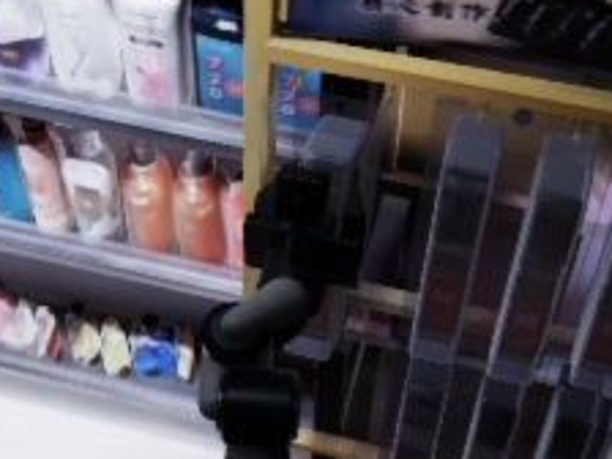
Operator: How far into the scene is the hanging packaged product at <542, 206>, counting from the camera? Round it. Tell me briefly.
Robot: Somewhere near 4 feet.
Operator: is the shampoo bottle at <206, 230> closer than 9.8 feet to the camera
(yes/no)
Robot: yes
Operator: Does pixel <427, 23> appear closer to the camera than pixel <77, 25> in this picture? (yes/no)
Robot: yes
Operator: How far off is pixel <411, 50> from whoever took this picture? Round it. Tell me briefly.
Robot: It's about 4 feet away.
Operator: Which of pixel <594, 36> and pixel <132, 222> is at the greater distance from the camera? Tell me briefly.
Robot: It would be pixel <132, 222>.
Operator: Find the depth of pixel <20, 9>. Round it. Tell me briefly.
Robot: Approximately 5 feet.
Operator: please estimate depth for pixel <411, 170>
Round it. Tell me briefly.
Robot: Roughly 5 feet.
